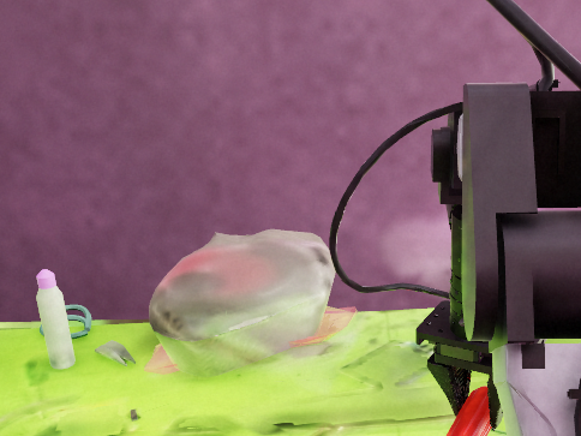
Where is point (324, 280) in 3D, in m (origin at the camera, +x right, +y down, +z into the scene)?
(0.046, 0.083, 1.062)

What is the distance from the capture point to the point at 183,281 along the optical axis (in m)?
1.010

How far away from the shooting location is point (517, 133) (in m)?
0.365

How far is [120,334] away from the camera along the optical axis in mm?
1112

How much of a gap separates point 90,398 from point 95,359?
0.098 m

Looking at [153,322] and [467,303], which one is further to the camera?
[153,322]

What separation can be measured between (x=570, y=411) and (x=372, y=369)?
0.655 m

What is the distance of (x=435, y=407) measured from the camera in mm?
882

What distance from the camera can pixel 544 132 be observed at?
0.395 meters

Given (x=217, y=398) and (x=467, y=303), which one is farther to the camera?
(x=217, y=398)

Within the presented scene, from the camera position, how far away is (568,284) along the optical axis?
34.0 cm

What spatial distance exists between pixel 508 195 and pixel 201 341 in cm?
63.7

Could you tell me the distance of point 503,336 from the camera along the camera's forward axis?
1.140 ft

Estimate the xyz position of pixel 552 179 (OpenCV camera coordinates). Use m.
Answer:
(0.133, -0.020, 0.396)

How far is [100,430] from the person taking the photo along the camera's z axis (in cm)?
88.5

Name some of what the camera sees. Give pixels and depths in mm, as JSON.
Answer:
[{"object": "bag", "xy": [232, 309], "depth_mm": 976}, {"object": "glue bottle", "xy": [58, 344], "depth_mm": 1014}, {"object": "red handled screwdriver", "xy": [477, 424], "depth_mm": 664}]

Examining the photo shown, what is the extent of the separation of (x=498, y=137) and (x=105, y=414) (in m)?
0.682
